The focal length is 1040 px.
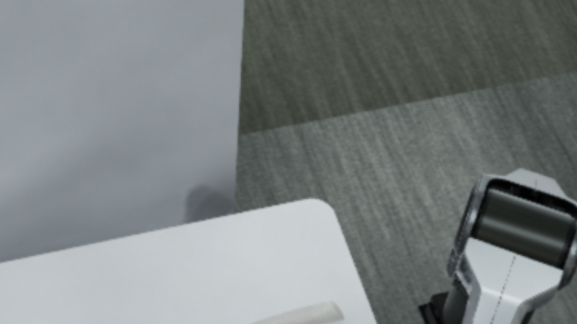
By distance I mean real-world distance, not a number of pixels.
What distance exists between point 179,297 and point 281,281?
0.126 metres

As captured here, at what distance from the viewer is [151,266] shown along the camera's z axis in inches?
50.49

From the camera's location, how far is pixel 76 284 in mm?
1260

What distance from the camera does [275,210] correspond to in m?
1.344

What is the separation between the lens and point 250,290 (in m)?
1.271

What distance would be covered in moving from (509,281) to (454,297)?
0.355m

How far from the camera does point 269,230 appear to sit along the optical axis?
1.325 m

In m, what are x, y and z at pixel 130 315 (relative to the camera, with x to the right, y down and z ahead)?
(-0.188, 0.183, 1.240)

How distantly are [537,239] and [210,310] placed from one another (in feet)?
1.761

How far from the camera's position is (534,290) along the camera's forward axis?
31.87 inches

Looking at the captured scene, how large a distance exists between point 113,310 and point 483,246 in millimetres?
566

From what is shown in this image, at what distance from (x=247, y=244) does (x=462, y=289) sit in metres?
0.300

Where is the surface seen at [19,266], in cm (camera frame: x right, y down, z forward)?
(-32.7, 12.7, 127.0)

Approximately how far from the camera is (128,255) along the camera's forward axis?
1.289 metres

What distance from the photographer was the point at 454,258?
108.7 cm

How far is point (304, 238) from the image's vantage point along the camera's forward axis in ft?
4.337

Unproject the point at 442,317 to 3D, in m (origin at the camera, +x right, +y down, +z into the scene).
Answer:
(0.180, 0.182, 1.217)

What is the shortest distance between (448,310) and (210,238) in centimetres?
31.5
